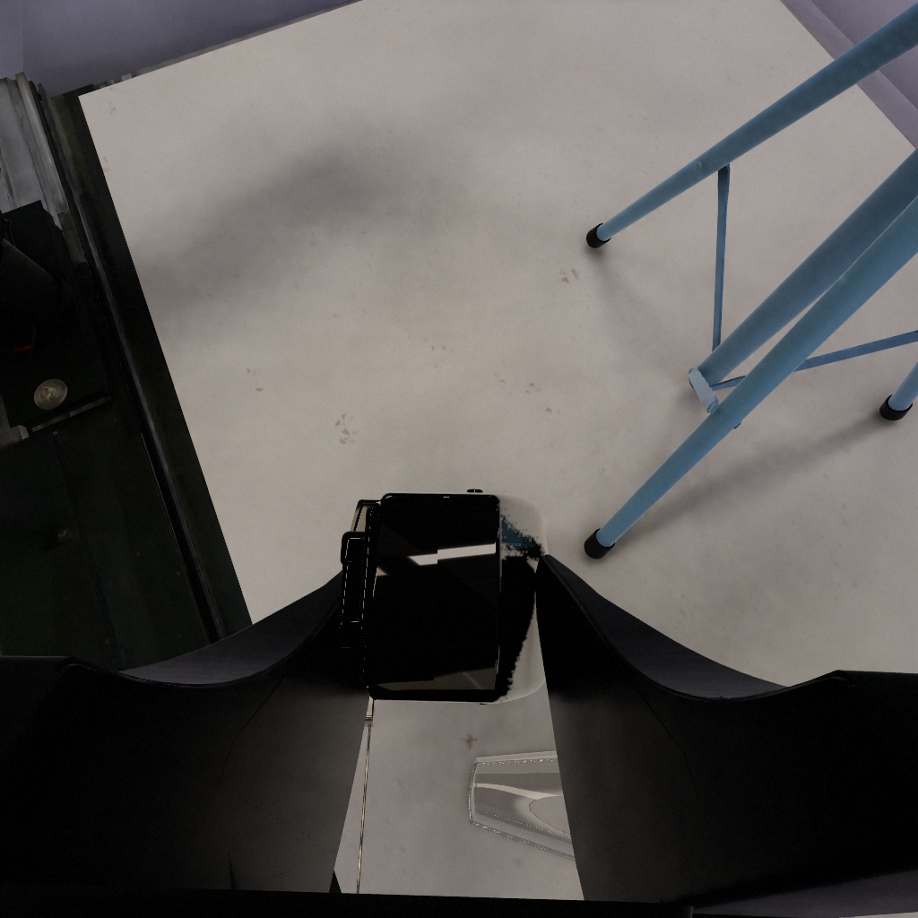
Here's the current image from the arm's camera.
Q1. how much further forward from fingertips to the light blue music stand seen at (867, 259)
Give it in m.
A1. 0.095 meters.

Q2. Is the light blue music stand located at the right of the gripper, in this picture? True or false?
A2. True.

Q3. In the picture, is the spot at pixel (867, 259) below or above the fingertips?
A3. Above.

